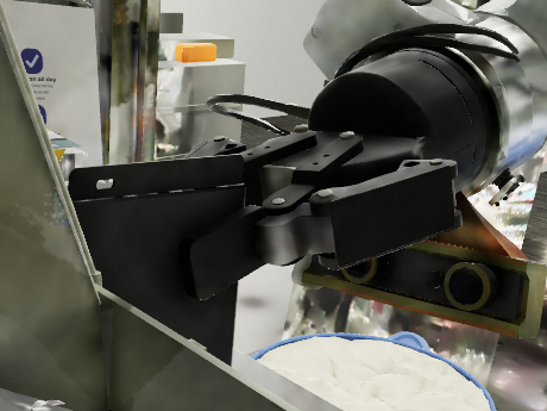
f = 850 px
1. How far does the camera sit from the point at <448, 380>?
85.6 inches
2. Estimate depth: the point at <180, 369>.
8.2 inches
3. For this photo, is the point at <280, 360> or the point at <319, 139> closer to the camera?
The point at <319, 139>
